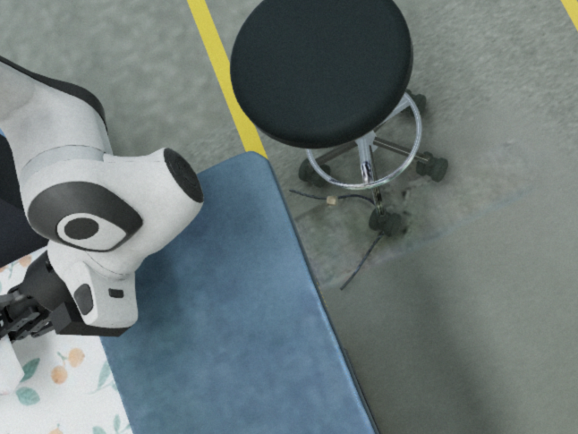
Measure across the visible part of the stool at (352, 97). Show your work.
Actual size ≈ 25.9 cm
Edges: (294, 146), (413, 46)
Apparent size = sqrt((413 - 294)^2 + (146 - 46)^2) = 155 px
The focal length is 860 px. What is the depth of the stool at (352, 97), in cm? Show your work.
Distance from the camera = focal length * actual size / apparent size = 860 * 25.9 / 155 = 143.7 cm
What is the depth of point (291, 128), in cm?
142.3
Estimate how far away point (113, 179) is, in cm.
85.7
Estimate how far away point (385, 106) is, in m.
1.419
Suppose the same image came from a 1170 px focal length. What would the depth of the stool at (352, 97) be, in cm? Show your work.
Distance from the camera = focal length * actual size / apparent size = 1170 * 25.9 / 155 = 195.5 cm
